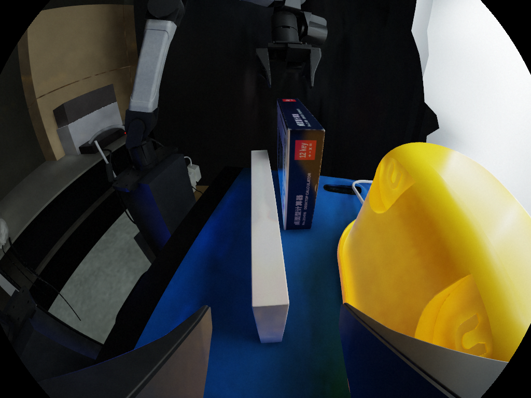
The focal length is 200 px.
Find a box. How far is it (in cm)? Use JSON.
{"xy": [263, 272], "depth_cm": 10.5}
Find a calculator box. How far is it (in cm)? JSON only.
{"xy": [299, 145], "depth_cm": 19.0}
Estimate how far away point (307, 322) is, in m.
0.166
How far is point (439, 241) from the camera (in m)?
0.079
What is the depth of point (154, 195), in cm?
39.7
